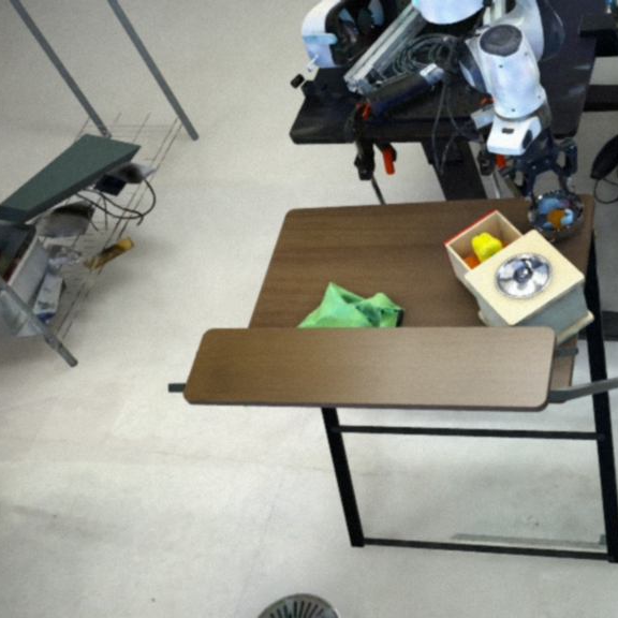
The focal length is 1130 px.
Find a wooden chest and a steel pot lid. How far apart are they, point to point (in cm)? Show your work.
Wooden chest: at (572, 313), depth ≈ 189.6 cm
Steel pot lid: at (523, 268), depth ≈ 187.3 cm
Gap across the image ≈ 11.4 cm
Depth gap = 189.6 - 187.3 = 2.3 cm
Distance = √(gap across the image² + depth gap²) = √(11.4² + 2.3²) = 11.6 cm
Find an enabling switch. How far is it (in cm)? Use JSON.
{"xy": [421, 77], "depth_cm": 223.5}
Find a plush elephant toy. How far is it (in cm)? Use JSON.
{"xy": [555, 218], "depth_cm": 203.9}
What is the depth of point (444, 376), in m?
1.79
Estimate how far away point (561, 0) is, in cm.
234.5
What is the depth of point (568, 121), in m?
2.12
